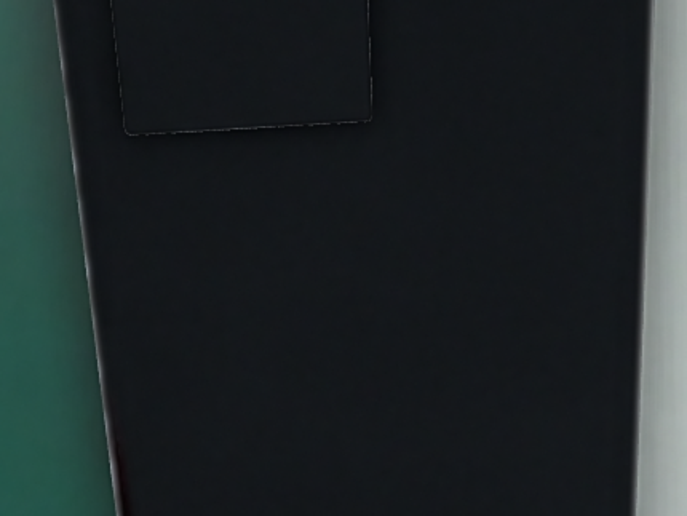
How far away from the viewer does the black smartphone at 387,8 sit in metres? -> 0.139 m
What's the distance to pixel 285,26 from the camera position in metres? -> 0.137 m
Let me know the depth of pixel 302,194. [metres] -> 0.143 m
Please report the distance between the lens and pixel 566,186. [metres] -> 0.143 m
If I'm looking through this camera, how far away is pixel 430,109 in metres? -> 0.141 m
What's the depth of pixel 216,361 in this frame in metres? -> 0.146 m
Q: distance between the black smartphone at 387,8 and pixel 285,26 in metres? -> 0.014 m
